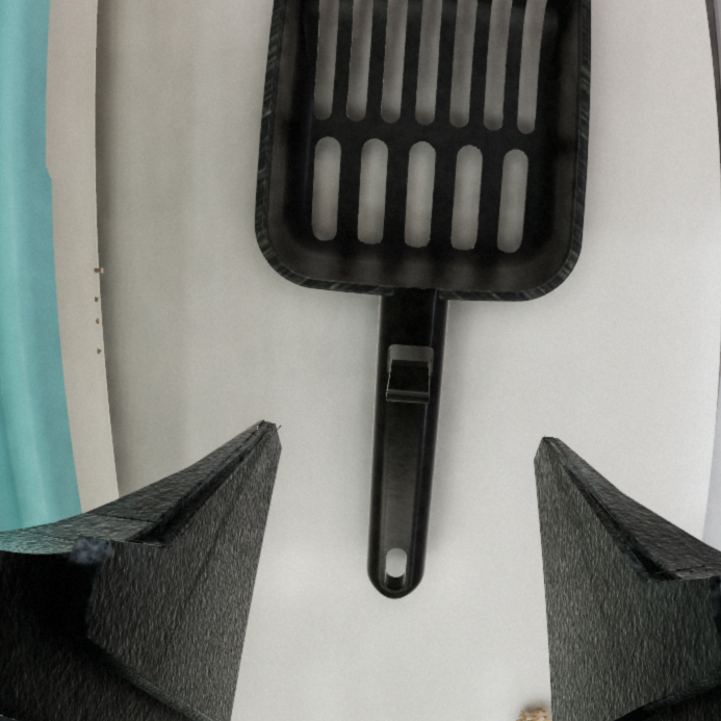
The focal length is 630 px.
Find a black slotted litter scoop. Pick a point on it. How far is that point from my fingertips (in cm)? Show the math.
Where the fingertips would meet: pixel (409, 422), depth: about 14.3 cm
Black slotted litter scoop: pixel (292, 73), depth: about 19.1 cm
Forward = object depth - fingertip depth = 19.1 - 14.3 = 4.8 cm
Right of the fingertips: about -3.7 cm
Down from the fingertips: about -10.7 cm
Total distance = sqrt(forward^2 + right^2 + down^2) = sqrt(4.8^2 + (-3.7)^2 + (-10.7)^2) = 12.3 cm
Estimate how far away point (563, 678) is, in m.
0.109
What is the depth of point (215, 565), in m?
0.104
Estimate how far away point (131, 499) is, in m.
0.092
